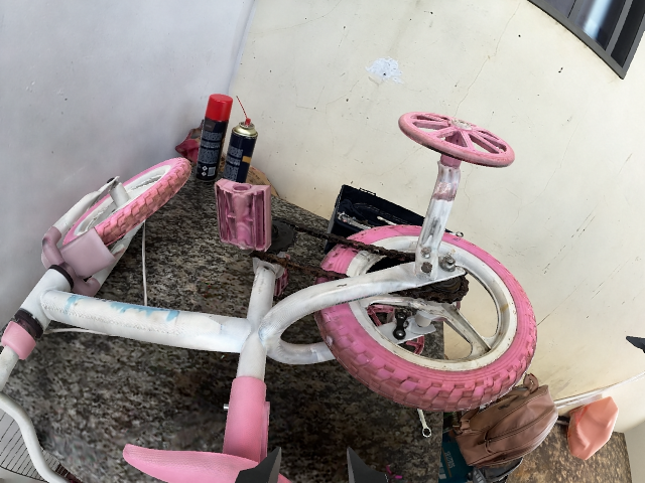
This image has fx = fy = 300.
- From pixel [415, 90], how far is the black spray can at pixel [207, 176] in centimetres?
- Roughly 56.3 cm.
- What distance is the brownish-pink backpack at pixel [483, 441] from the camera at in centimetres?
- About 67.0 cm from the camera.
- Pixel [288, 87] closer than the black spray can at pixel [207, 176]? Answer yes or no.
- No
